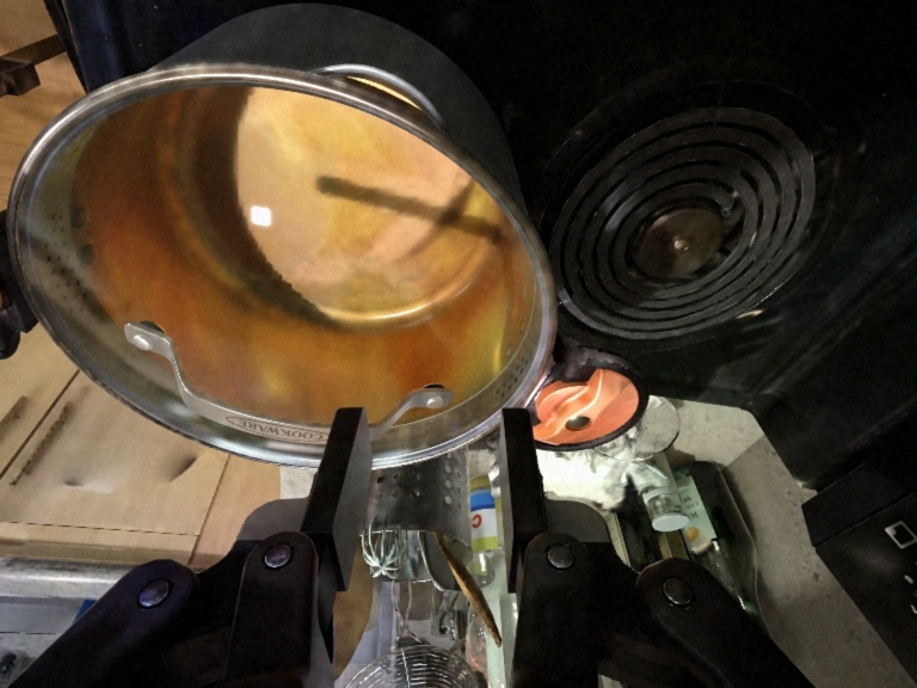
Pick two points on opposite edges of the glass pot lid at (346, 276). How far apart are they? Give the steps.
Actual size ≈ 21.3 cm
Edge pixels: (6, 225), (558, 308)
Apparent size = √((558 - 6)² + (308 - 225)²) = 558 px
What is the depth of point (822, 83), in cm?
28.2
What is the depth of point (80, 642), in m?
0.070
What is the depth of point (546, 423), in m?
0.252
